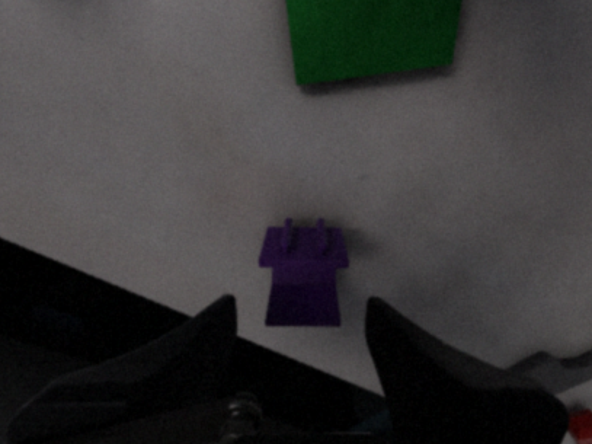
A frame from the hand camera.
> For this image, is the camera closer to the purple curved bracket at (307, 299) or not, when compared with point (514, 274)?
yes
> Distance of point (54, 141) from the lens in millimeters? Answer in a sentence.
From the viewpoint of this photo, point (54, 141) is 135 mm away.
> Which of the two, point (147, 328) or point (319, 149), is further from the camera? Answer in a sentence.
For point (147, 328) versus point (319, 149), the deeper object is point (147, 328).
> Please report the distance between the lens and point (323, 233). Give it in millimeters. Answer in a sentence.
The distance from the camera to point (323, 233) is 117 mm.
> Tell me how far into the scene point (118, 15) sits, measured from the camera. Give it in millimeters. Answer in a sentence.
In camera coordinates, point (118, 15) has a depth of 109 mm.
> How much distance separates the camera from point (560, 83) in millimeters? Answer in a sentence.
Along the camera's viewing axis, point (560, 83) is 109 mm out.
